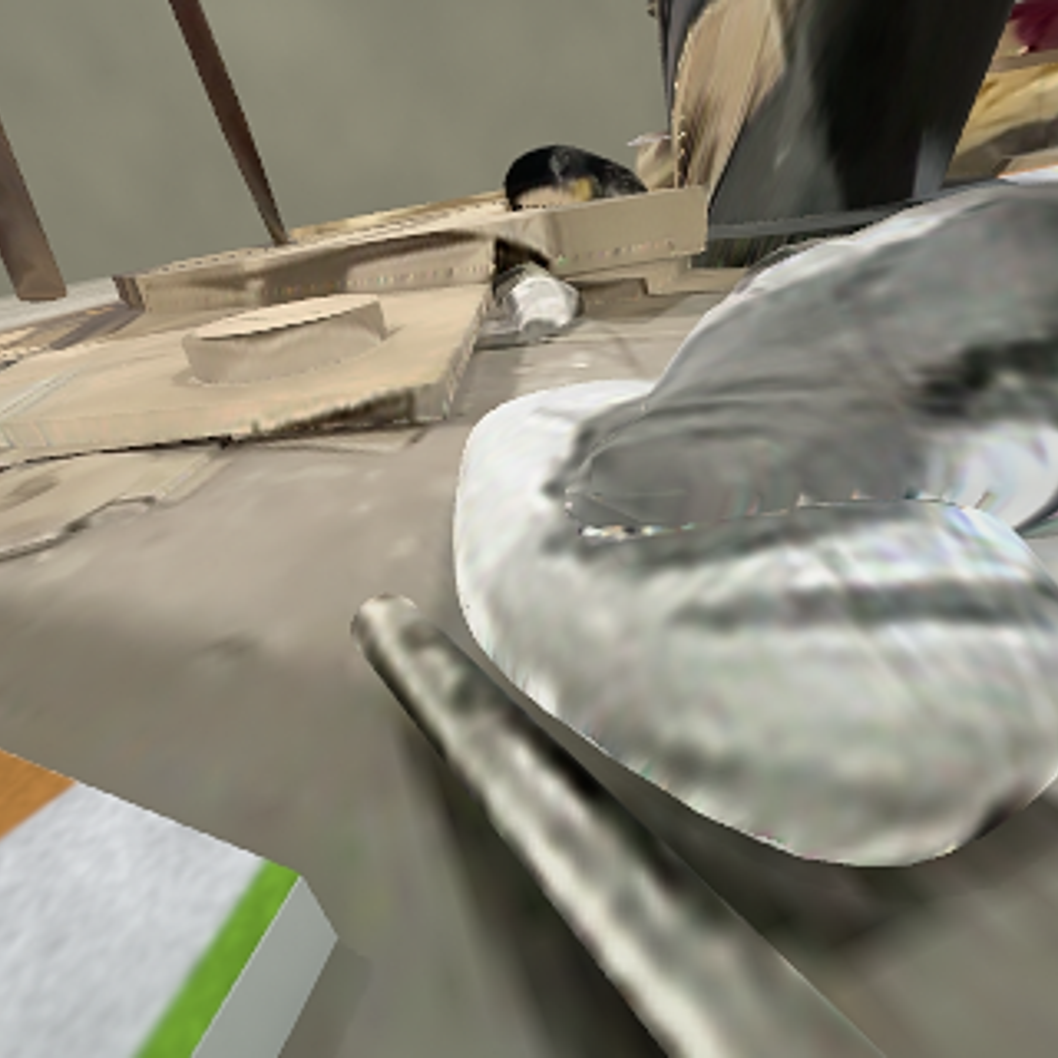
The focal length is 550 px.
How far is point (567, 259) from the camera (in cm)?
40.4
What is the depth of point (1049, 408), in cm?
9.1
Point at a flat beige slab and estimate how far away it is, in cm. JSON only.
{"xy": [322, 398], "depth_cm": 23.8}
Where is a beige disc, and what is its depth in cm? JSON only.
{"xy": [272, 338], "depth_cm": 26.4}
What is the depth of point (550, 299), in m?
0.336
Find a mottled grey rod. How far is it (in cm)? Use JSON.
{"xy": [649, 891], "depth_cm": 5.6}
